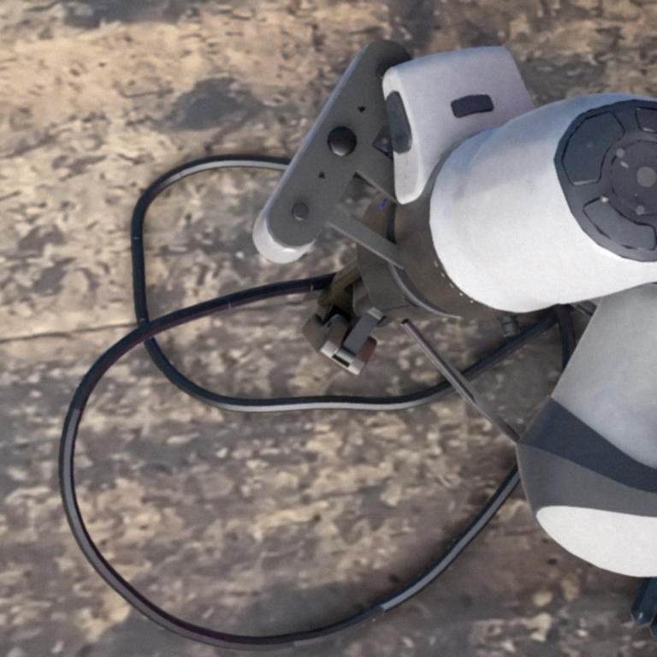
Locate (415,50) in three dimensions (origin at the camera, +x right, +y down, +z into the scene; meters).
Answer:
(0.054, -0.171, 1.220)

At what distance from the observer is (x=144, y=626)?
1121 millimetres

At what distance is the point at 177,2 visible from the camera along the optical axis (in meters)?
1.253

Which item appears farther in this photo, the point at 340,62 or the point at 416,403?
the point at 340,62

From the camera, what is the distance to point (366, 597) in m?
1.111

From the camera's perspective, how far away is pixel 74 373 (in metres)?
1.179

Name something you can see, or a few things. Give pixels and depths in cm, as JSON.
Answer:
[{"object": "black cable", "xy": [475, 528], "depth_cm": 110.4}]

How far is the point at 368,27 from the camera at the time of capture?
1.229 metres

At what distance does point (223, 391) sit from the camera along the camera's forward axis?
1162 mm

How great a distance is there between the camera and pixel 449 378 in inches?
39.67

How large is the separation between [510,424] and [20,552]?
293 mm

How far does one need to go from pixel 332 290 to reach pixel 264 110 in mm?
184

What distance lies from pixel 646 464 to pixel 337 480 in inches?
13.37

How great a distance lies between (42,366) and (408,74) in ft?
1.145

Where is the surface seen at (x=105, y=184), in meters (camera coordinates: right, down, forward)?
(-0.137, -0.089, 1.218)

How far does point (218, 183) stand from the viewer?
1.208m

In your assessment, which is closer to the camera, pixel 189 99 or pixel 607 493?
pixel 607 493

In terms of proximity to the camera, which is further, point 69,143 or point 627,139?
point 69,143
